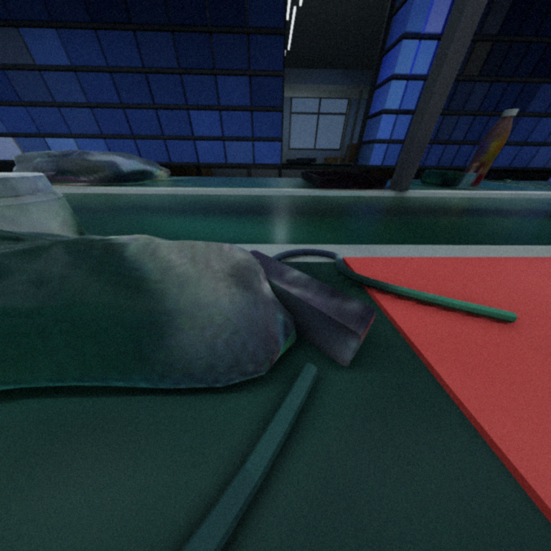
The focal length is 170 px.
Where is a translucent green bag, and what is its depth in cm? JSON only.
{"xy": [158, 334], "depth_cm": 5.4}
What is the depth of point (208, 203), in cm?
38.5
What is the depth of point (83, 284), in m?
0.053
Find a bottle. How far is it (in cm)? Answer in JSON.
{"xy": [479, 158], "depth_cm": 55.4}
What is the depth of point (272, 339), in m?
0.065
